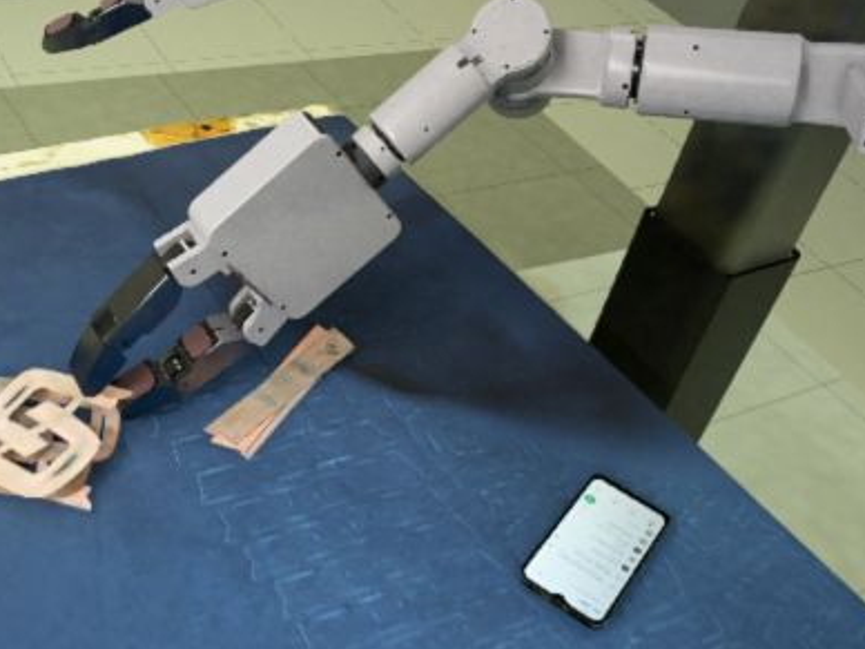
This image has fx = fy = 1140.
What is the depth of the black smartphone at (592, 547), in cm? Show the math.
Real size ≈ 7.8 cm
Opposite edges: (555, 523), (637, 577)
Apparent size = √((637 − 555)² + (577 − 523)²) = 98 px
Depth = focal length × real size / apparent size = 1140 × 7.8 / 98 = 90.7 cm
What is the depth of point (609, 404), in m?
1.11
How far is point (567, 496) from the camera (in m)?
1.01
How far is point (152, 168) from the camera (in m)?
1.30
